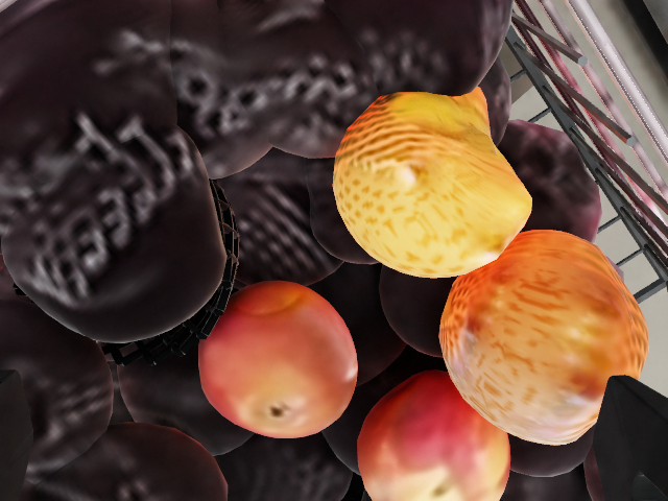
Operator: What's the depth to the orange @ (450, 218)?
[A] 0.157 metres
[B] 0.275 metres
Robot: [B]
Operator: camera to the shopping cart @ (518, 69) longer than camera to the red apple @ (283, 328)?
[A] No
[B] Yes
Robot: [B]
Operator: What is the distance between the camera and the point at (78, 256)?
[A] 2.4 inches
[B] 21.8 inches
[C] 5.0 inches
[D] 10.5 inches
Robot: [D]
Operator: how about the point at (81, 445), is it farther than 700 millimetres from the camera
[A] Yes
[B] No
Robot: [B]
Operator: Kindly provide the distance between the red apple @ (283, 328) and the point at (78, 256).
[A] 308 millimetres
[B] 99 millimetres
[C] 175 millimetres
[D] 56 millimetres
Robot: [B]
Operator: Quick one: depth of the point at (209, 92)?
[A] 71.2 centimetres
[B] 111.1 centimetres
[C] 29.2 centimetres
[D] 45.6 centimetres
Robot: [C]
